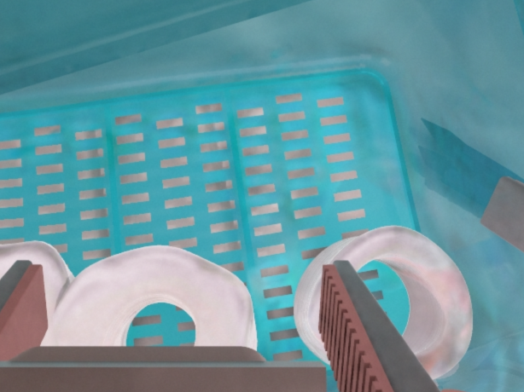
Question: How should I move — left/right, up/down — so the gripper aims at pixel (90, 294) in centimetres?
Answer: 3.7 left; 3.1 down

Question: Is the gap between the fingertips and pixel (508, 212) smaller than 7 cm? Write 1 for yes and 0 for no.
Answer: 0

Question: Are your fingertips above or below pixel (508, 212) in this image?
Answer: below

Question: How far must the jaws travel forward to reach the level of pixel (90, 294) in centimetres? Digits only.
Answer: 4.8

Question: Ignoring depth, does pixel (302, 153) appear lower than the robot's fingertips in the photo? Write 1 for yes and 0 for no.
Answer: 0

